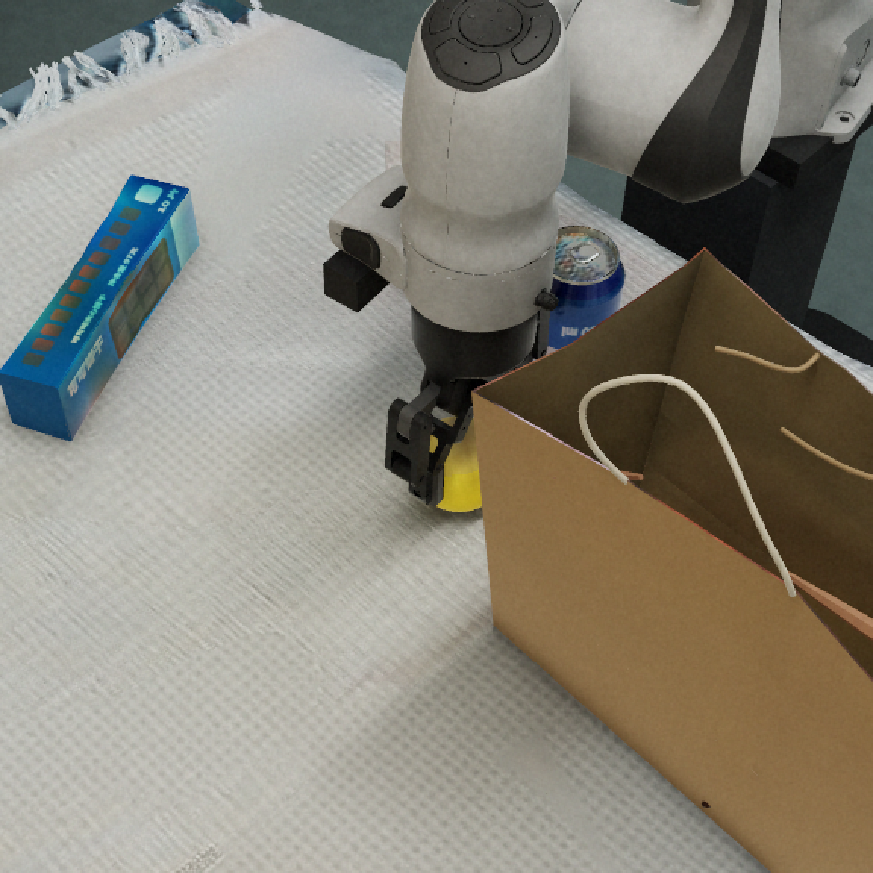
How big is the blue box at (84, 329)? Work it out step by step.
Actual span ≈ 21.6 cm
Endpoints: (21, 427), (178, 185)
Apparent span = √((178 - 21)² + (427 - 185)²) = 288 px
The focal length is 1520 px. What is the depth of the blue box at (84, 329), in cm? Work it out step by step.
Distance = focal length · actual span / apparent span = 1520 · 21.6 / 288 = 114.0 cm
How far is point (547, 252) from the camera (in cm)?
83.5
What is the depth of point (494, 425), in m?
0.730
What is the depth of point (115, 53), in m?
1.332
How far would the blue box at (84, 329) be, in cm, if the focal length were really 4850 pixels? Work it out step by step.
Distance = focal length · actual span / apparent span = 4850 · 21.6 / 288 = 363.8 cm
